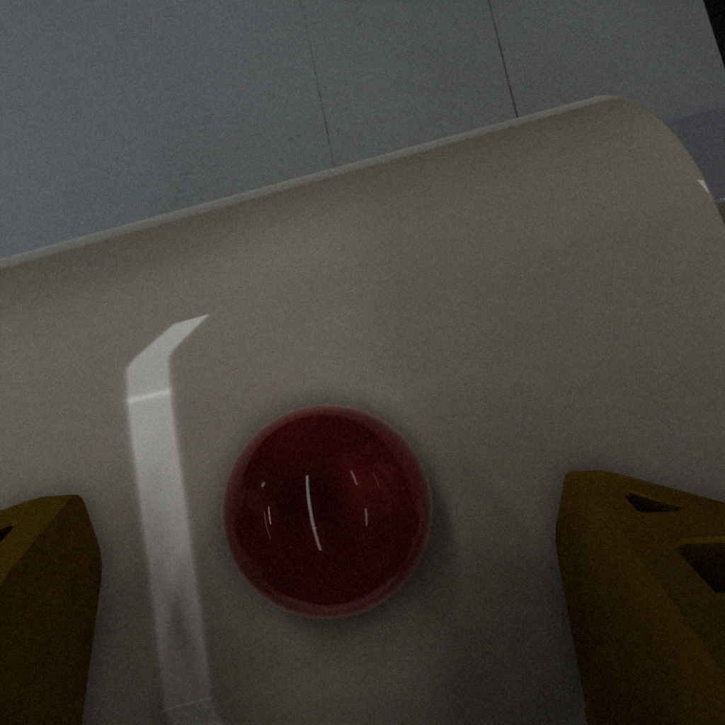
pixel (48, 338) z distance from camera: 113 mm
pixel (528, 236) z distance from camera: 115 mm
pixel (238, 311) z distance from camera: 112 mm
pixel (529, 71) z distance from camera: 357 mm
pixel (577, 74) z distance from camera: 357 mm
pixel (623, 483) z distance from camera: 87 mm
